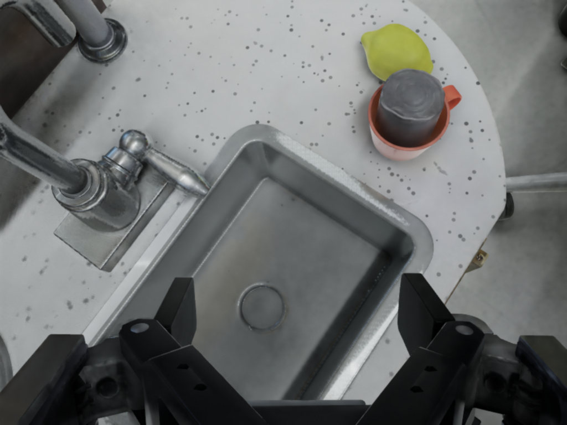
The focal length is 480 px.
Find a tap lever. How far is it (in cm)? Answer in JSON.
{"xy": [129, 148], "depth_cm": 34.4}
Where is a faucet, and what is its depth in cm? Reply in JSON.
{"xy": [73, 181], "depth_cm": 29.9}
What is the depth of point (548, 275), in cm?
88.4
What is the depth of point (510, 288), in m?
0.884
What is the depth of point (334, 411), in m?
0.111
